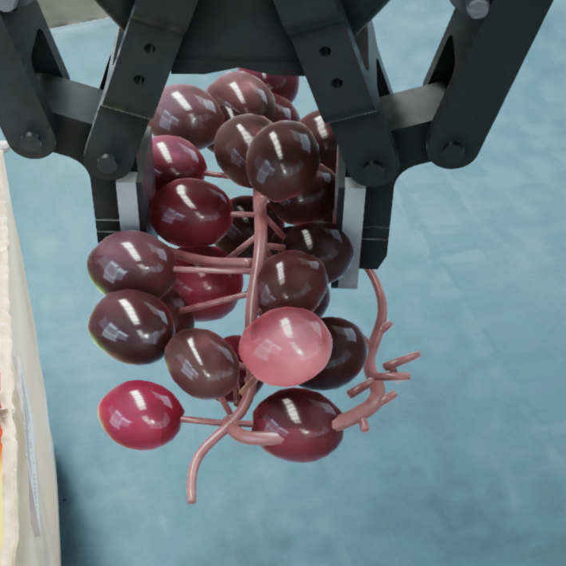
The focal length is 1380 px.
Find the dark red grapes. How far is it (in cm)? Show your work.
Pixel: (167, 278)
Edges: (89, 333), (343, 233)
Size in pixels = √((343 - 89)² + (333 - 233)²) = 273 px
True size ≈ 6.7 cm
Distance = focal length · true size / size in pixels = 1380 · 6.7 / 273 = 33.9 cm
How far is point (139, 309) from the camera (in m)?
0.325
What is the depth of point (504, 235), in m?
0.677
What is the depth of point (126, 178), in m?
0.339
